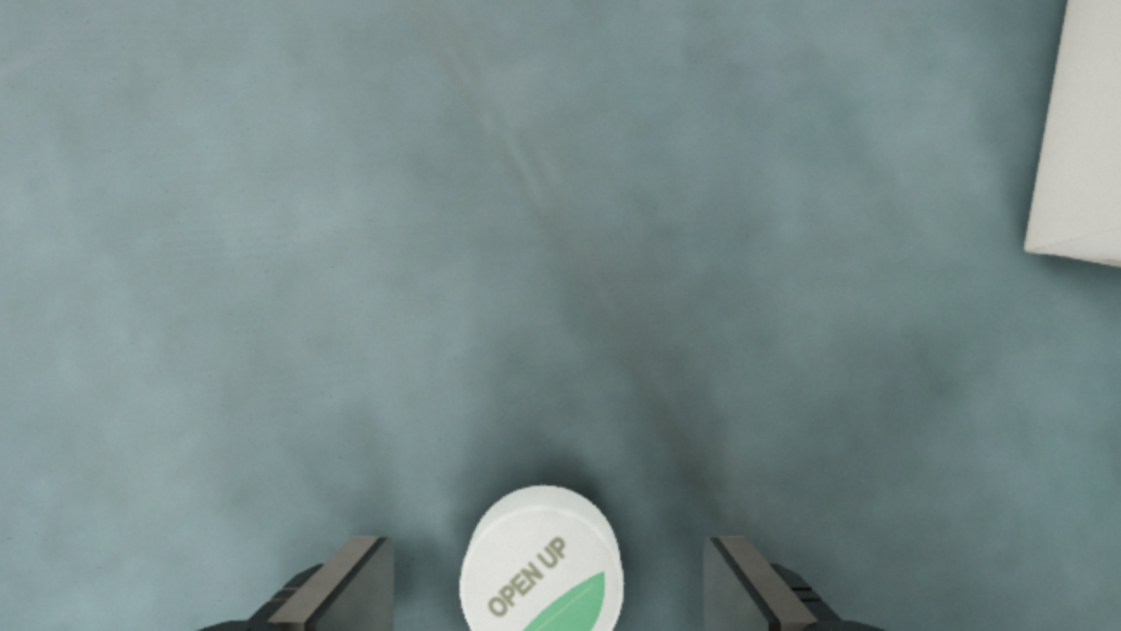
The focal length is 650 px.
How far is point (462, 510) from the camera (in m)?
0.14
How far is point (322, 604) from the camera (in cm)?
9.0
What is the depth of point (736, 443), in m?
0.14
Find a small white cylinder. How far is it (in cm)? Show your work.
Position in the image: (525, 543)
Endpoints: (461, 579), (623, 579)
Size in pixels = 623 − 461 = 162 px
Actual size ≈ 3.0 cm
Depth = focal length × actual size / size in pixels = 650 × 3.0 / 162 = 12.0 cm
